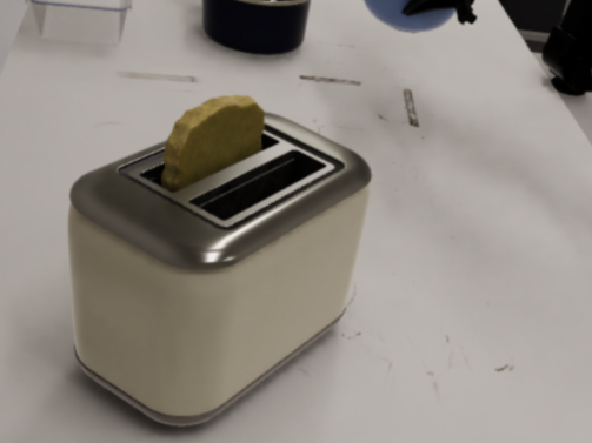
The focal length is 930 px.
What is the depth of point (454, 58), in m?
1.535
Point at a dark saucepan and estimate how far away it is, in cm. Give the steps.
Pixel: (239, 26)
Endpoints: (201, 14), (305, 29)
Span in pixels = sqrt((305 - 201)**2 + (29 - 14)**2) = 105 px
True span ~ 15.5 cm
Distance from the camera = focal length * true span / span in pixels = 930 * 15.5 / 105 = 137.3 cm
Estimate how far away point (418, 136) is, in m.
1.280
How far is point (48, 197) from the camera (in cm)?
99.3
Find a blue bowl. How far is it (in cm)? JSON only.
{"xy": [381, 9], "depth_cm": 118.8}
